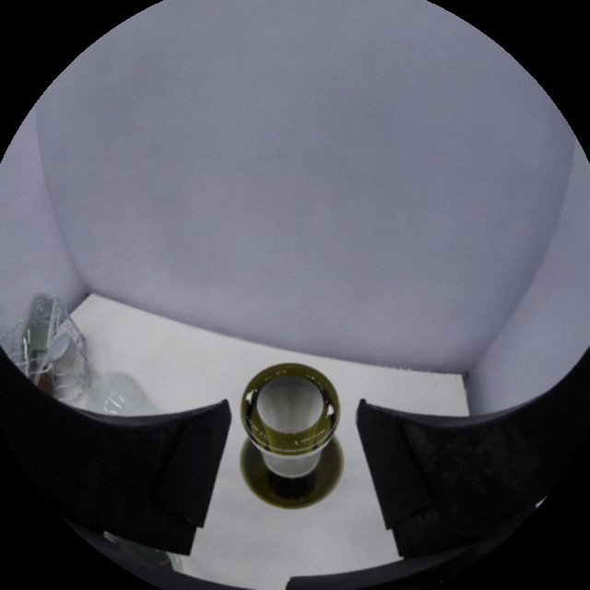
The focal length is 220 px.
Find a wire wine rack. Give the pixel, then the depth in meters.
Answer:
[84,342], 0.389 meters

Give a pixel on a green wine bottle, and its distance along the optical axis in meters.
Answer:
(282, 427), 0.095 meters

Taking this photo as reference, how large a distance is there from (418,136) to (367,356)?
368 millimetres

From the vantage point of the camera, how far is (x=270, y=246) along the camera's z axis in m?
0.306

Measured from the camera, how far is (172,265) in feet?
1.236

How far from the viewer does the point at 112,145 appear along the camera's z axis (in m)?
0.235

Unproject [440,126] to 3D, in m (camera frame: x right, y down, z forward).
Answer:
(0.157, -0.182, 0.155)

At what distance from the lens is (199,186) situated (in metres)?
0.268

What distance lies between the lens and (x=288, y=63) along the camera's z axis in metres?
0.148

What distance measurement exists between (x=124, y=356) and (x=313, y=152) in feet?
1.729

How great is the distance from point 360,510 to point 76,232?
2.907 feet

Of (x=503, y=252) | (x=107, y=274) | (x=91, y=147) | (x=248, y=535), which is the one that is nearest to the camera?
(x=248, y=535)

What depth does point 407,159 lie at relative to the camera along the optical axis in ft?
0.629

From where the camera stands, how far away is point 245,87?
17.4cm

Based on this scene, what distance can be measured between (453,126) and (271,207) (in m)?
0.247

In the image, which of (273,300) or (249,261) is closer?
(249,261)

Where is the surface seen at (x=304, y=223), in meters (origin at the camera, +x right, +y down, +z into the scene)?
(0.012, -0.091, 0.273)

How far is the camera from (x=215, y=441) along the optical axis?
77mm

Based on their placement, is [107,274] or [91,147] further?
[107,274]
